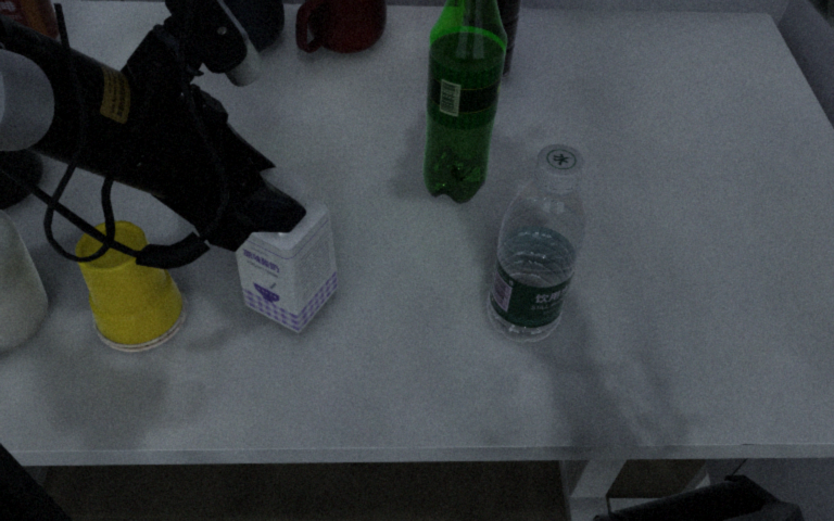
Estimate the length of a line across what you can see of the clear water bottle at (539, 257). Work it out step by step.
True size ≈ 5.8 cm
Opposite edges: (497, 248), (576, 266)
Size in pixels = √((576 - 497)² + (266 - 248)²) = 81 px
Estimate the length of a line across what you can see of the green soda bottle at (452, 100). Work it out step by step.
True size ≈ 6.0 cm
Opposite edges: (425, 99), (498, 103)
Size in pixels = √((498 - 425)² + (103 - 99)²) = 73 px
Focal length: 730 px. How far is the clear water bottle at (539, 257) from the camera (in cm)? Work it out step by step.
Distance from the camera = focal length × true size / size in pixels = 730 × 5.8 / 81 = 52.3 cm
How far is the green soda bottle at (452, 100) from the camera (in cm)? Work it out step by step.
Distance from the camera = focal length × true size / size in pixels = 730 × 6.0 / 73 = 60.0 cm
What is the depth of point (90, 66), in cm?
36.9
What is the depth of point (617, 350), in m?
0.59
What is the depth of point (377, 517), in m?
1.25
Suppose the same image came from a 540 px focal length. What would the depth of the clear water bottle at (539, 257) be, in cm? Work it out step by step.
Distance from the camera = focal length × true size / size in pixels = 540 × 5.8 / 81 = 38.7 cm
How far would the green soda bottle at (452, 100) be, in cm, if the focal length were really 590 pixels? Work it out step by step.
Distance from the camera = focal length × true size / size in pixels = 590 × 6.0 / 73 = 48.5 cm
